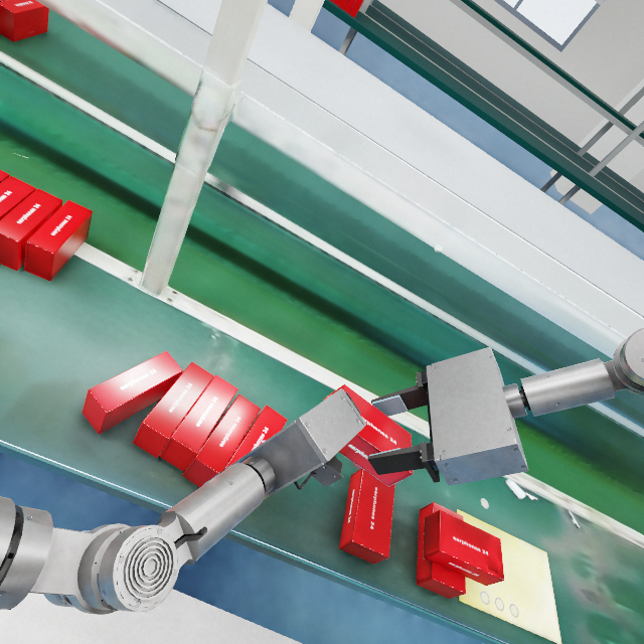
straight-line distance the grey metal post at (208, 116) to the spot at (215, 392): 37.4 centimetres
the red box at (454, 547) z-depth: 68.2 centimetres
estimated depth of the spot at (215, 392): 66.4 centimetres
the spot at (197, 569) vs the grey metal post at (208, 116) depth delta: 55.0 centimetres
farther item, the spot at (256, 309) vs the spot at (255, 598): The spot at (255, 598)
